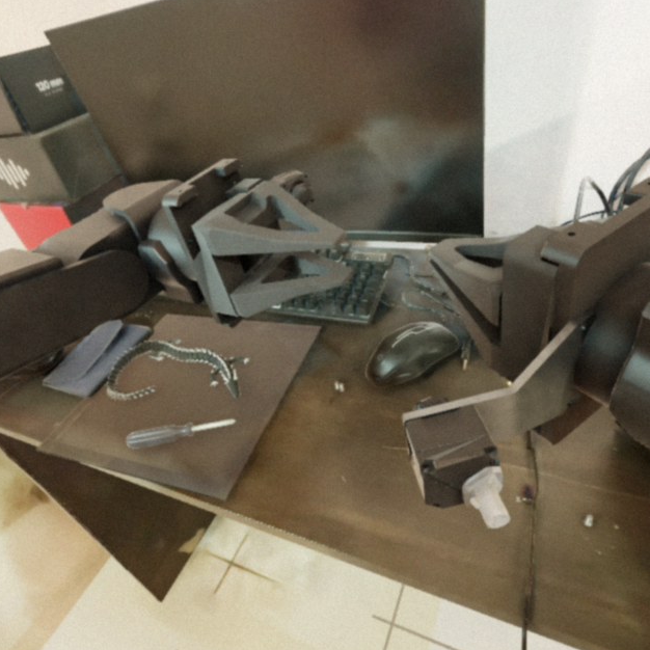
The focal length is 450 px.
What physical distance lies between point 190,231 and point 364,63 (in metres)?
0.318

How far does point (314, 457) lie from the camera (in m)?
0.481

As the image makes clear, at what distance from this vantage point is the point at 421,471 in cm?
14.4

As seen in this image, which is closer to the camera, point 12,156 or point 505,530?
point 505,530

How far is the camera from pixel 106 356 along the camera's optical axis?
2.233ft

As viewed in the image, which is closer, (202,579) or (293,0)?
(293,0)

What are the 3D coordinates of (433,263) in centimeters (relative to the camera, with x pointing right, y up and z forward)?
(6.1, 3.5, 25.5)

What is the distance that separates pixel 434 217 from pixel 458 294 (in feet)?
1.232

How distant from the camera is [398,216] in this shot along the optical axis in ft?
1.962

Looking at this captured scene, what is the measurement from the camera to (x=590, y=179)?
1.731 ft

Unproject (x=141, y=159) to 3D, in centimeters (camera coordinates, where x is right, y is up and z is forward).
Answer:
(-27.2, 24.6, 67.5)

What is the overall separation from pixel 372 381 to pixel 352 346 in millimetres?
81

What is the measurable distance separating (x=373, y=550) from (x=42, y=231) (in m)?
0.732

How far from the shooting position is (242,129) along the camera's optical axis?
59.1 centimetres

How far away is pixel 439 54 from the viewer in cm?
45.0

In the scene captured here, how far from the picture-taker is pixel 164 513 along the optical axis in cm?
111.9

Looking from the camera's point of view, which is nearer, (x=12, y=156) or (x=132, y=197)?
(x=132, y=197)
